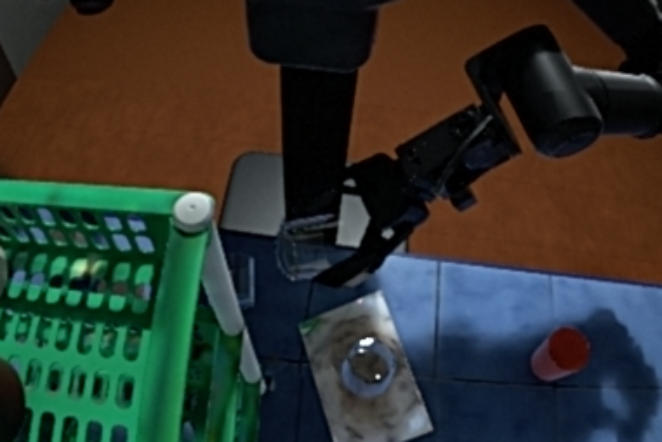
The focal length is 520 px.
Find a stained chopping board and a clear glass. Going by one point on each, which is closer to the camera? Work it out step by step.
Stained chopping board: at (350, 413), depth ≈ 70.8 cm
Clear glass: at (301, 256), depth ≈ 57.4 cm
Comparison: 57.4 < 70.8
Answer: clear glass
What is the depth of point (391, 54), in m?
2.40
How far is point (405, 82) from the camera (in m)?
2.31
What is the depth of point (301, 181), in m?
1.23
